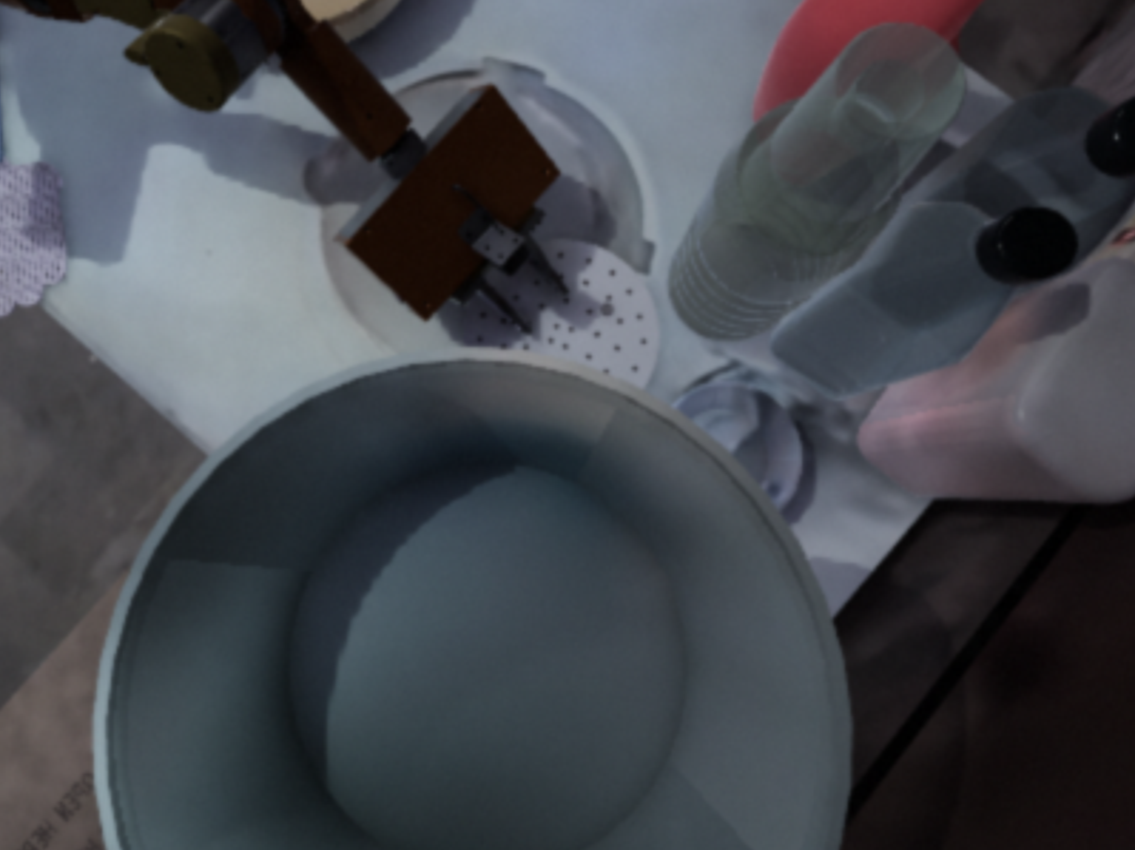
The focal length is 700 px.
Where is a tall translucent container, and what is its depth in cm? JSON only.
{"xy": [843, 157], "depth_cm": 31.6}
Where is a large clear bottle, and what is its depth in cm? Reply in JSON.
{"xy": [780, 262], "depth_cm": 39.8}
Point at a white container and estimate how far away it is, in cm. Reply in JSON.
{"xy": [1034, 416], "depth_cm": 37.8}
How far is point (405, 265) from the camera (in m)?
0.505
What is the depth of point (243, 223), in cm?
62.3
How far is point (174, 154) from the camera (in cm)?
63.2
